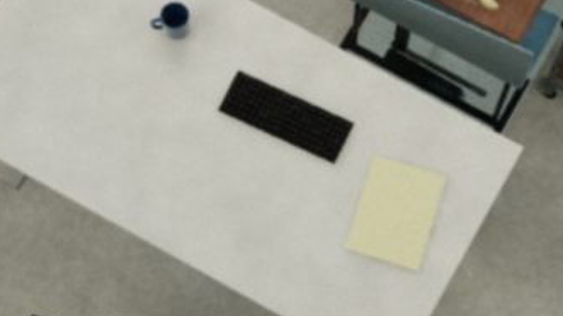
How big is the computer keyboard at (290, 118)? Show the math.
Physical span ≈ 36.0 cm
Opposite edges: (228, 90), (344, 144)
Span in pixels = √((344 - 228)² + (144 - 90)²) = 128 px
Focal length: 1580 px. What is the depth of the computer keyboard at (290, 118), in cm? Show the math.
Depth = focal length · physical span / span in pixels = 1580 · 36.0 / 128 = 444.4 cm
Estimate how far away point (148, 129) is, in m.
4.39
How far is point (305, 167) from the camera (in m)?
4.37
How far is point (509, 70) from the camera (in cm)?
465.8
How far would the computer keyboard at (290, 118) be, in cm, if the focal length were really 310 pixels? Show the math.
Depth = focal length · physical span / span in pixels = 310 · 36.0 / 128 = 87.2 cm
